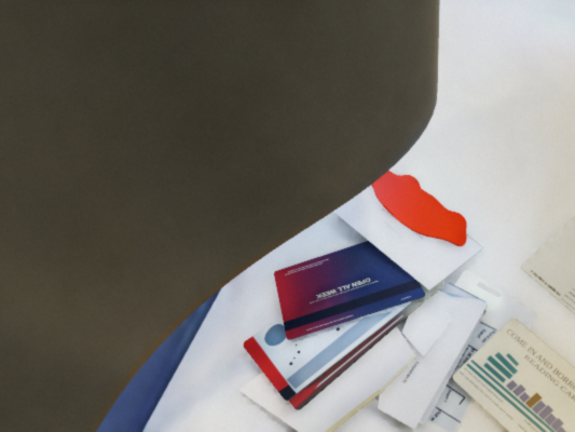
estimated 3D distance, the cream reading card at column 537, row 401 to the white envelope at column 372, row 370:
9.6 centimeters.
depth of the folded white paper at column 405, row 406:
35.5 centimeters.
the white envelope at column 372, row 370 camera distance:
36.8 centimeters.
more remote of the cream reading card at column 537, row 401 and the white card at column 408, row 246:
The white card.
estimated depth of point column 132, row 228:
20.7 centimeters.
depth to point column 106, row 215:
19.5 centimeters.
